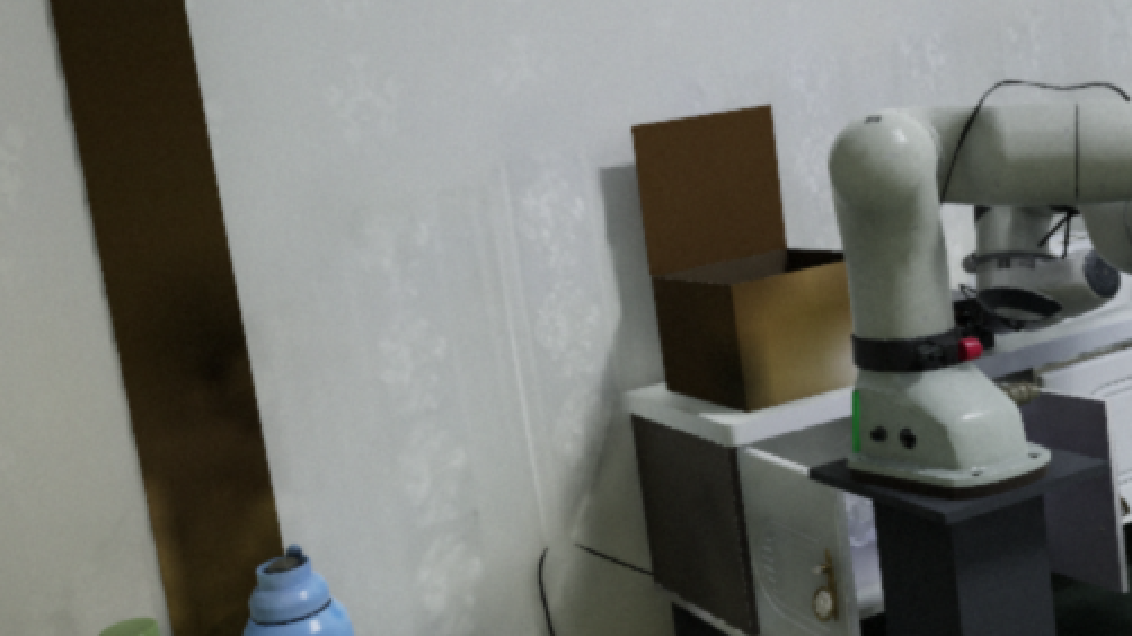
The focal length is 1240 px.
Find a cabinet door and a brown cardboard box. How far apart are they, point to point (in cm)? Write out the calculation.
Cabinet door: at (776, 504), depth ≈ 169.3 cm
Brown cardboard box: at (713, 172), depth ≈ 200.9 cm
Gap across the image ≈ 48.4 cm
Depth gap = 200.9 − 169.3 = 31.6 cm
Straight-line distance = √(gap across the image² + depth gap²) = √(48.4² + 31.6²) = 57.8 cm
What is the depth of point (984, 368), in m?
1.914
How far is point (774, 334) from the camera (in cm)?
179.1
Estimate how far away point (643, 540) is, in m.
2.071
